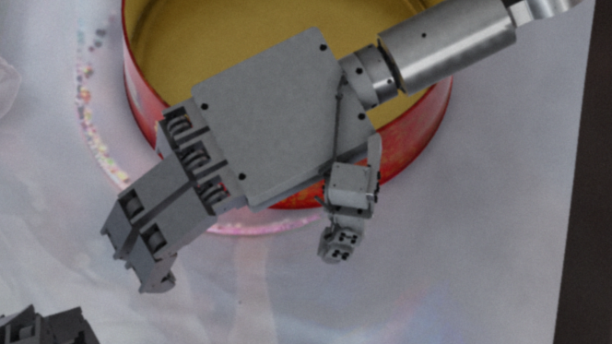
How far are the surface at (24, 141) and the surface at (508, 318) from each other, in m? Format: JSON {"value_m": 0.42}
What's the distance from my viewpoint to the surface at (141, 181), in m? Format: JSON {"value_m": 1.89}
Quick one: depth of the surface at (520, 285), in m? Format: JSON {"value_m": 2.11}
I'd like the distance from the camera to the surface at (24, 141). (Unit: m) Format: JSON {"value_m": 2.17}
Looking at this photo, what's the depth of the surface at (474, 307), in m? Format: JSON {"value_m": 2.10}
